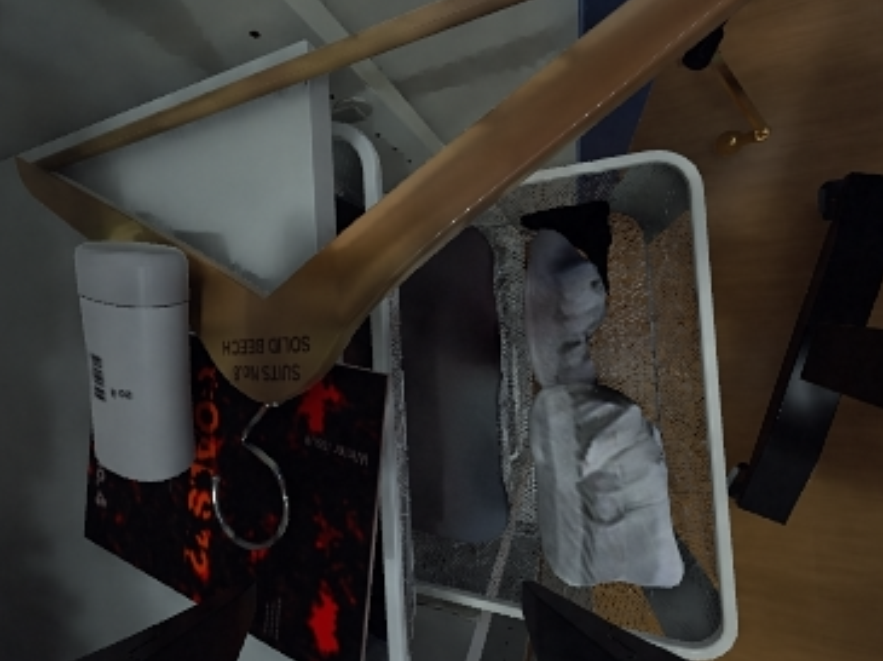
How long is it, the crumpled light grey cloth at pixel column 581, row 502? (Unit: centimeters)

Approx. 19.5 centimeters

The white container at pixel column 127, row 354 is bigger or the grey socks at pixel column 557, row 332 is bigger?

The grey socks

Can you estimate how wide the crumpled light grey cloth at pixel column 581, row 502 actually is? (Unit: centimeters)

Approx. 12.6 centimeters

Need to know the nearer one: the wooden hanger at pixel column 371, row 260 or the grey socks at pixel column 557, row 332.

The wooden hanger

